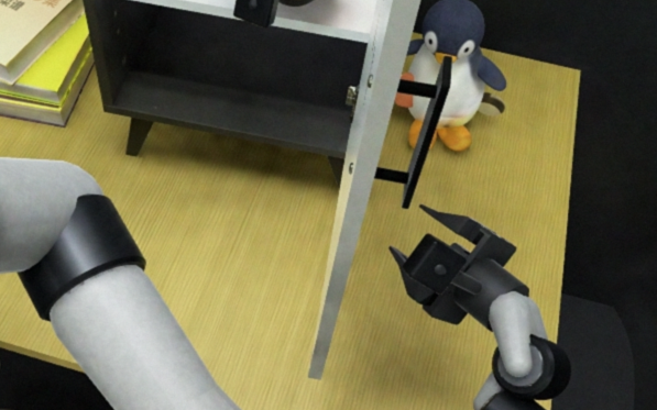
[request] Depth estimate for point (51,217), please.
[reply] 508 mm
[request] Compared with the beige book at (7,2), is point (19,232) farther from the camera?
[reply] no
[request] Work out how far point (321,321) is from the camera's viewpoint.
[reply] 749 mm
[request] Order point (155,325) and the yellow book at (59,58) by distance to the camera: which is closest?
[reply] point (155,325)
[request] How much distance separates the camera from point (521,331)?
[reply] 699 mm
[request] What is the direct line distance between the beige book at (7,2) and the yellow book at (59,58)?
[reply] 128 mm
[request] Is the distance from the camera to point (284,54) smaller than the distance from the camera to point (201,400)?
[reply] no
